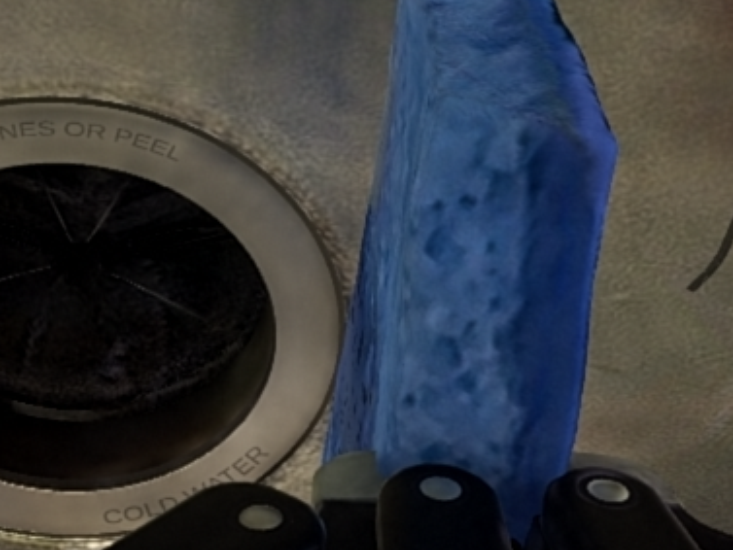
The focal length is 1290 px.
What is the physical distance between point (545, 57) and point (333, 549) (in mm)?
58

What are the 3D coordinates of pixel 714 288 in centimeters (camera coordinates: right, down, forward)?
(7.2, 0.3, 27.4)

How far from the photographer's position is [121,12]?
0.225 m

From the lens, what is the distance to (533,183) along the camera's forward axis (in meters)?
0.125

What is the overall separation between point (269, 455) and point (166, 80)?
98 mm

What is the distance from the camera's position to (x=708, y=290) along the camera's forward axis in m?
0.274

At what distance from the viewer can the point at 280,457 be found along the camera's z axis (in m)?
0.295

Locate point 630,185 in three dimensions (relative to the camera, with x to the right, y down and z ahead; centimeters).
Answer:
(5.2, -1.8, 25.7)

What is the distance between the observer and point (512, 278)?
12.6 cm

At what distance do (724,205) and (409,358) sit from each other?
14.8cm

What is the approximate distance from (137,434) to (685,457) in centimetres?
12.9

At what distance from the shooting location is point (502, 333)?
0.128 m

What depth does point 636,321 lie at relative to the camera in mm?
278

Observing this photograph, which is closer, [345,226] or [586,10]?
[586,10]

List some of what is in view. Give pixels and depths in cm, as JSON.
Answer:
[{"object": "blue sponge", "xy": [457, 240], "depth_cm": 12.7}]

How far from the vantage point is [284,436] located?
0.291 m
